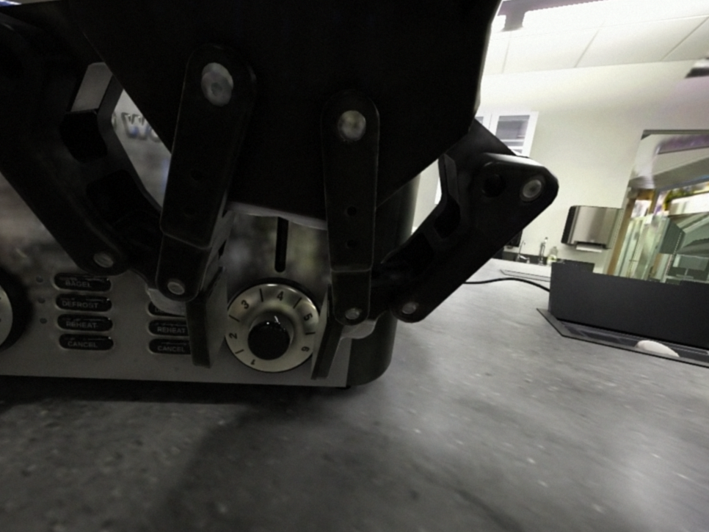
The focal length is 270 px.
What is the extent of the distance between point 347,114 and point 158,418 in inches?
6.42

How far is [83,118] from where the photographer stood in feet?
0.234

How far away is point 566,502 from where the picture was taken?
117 millimetres

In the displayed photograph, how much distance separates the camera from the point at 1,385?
14.0 cm

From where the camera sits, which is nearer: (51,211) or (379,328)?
(51,211)

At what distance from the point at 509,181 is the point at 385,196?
0.099ft

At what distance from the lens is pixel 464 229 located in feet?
0.258

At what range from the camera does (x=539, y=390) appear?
0.676ft

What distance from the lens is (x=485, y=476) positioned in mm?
125

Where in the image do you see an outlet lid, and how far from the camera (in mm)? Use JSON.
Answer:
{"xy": [613, 294], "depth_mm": 428}

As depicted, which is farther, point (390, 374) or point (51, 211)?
point (390, 374)

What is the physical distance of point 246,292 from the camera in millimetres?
132

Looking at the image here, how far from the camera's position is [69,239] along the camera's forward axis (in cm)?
7.0

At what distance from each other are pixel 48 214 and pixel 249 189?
0.162 ft

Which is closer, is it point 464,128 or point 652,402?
point 464,128

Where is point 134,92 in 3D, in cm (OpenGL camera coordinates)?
(-4.5, 3.5, -5.5)

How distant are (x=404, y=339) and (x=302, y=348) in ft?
0.506

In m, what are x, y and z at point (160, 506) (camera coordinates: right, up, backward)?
(-0.069, -0.086, -0.094)
